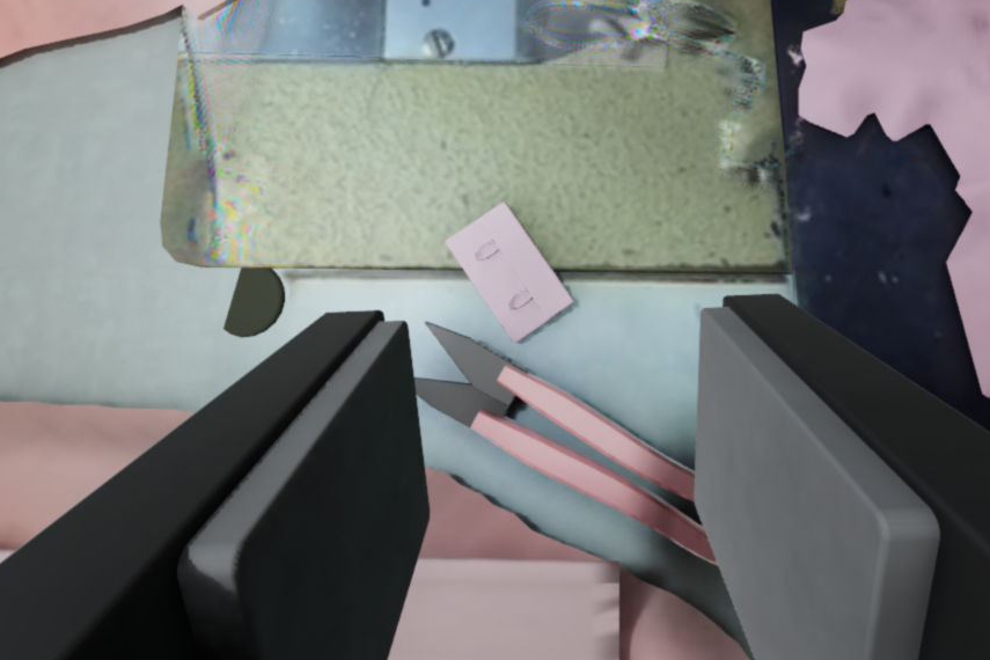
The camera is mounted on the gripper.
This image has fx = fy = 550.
To aim at the sewing machine slide plate located at (310, 13), where should the TCP go, across and up or down? In inches, please. Answer in JSON. Positive means right and down.

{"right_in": -2.7, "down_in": -2.6}

Ignoring left-right and up-down, how far ahead of the fingers along the tool axis is the pink handled thread snips located at (485, 380)? In inches, please. Answer in JSON.

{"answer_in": 2.7}

Is the pink handled thread snips located at (485, 380) left or right of the gripper, and by how much? In inches, please. Answer in JSON. Positive means right.

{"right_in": -0.7}

